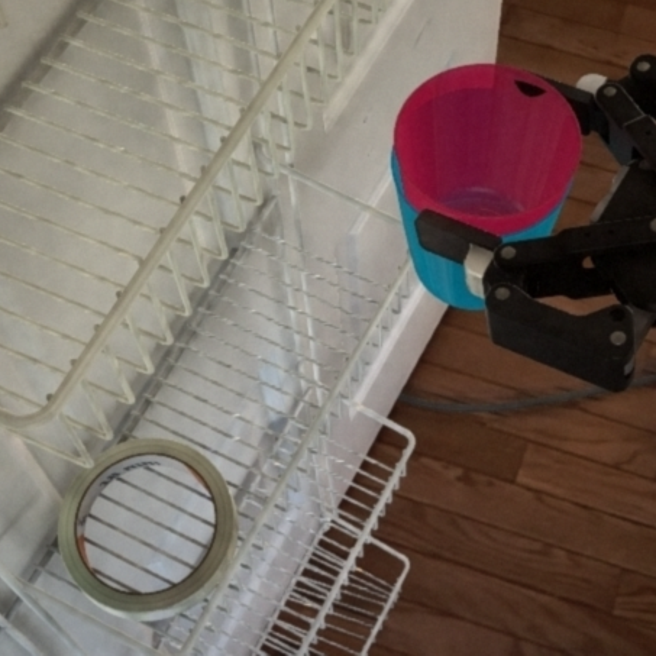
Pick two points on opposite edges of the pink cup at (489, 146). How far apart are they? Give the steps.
True span ~ 7.8 cm
Edges: (396, 119), (574, 171)
Apparent span = sqrt((574 - 396)**2 + (171 - 119)**2) = 185 px
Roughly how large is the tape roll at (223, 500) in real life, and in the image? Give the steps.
True span ~ 9.8 cm
Edges: (66, 570), (228, 489)
Apparent span = sqrt((228 - 66)**2 + (570 - 489)**2) = 181 px
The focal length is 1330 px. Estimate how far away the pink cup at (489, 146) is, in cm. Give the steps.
Depth = focal length * true span / apparent span = 1330 * 7.8 / 185 = 56.1 cm
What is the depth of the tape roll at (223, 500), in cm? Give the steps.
Depth = focal length * true span / apparent span = 1330 * 9.8 / 181 = 72.0 cm
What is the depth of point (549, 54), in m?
1.877
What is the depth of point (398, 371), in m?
1.546
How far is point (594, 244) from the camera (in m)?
0.505
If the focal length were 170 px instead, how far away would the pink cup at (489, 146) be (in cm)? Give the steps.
Depth = focal length * true span / apparent span = 170 * 7.8 / 185 = 7.2 cm
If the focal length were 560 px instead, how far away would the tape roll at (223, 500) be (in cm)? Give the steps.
Depth = focal length * true span / apparent span = 560 * 9.8 / 181 = 30.3 cm
